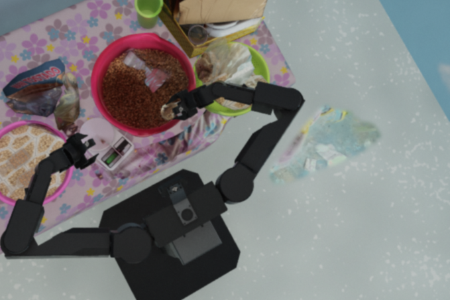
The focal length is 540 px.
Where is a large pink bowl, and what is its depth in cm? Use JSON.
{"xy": [142, 42], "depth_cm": 223.1}
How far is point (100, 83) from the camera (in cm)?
222.2
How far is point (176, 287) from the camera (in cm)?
282.9
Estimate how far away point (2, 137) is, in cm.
214.8
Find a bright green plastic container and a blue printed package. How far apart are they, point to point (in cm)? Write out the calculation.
Bright green plastic container: at (153, 4), depth: about 235.9 cm
Blue printed package: at (23, 84), depth: about 225.3 cm
Gap in the image plane: about 64.7 cm
Depth gap = 235.9 - 225.3 = 10.6 cm
Total distance = sqrt(gap in the image plane^2 + depth gap^2) = sqrt(64.7^2 + 10.6^2) = 65.6 cm
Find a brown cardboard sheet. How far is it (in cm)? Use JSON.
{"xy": [211, 0], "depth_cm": 220.9}
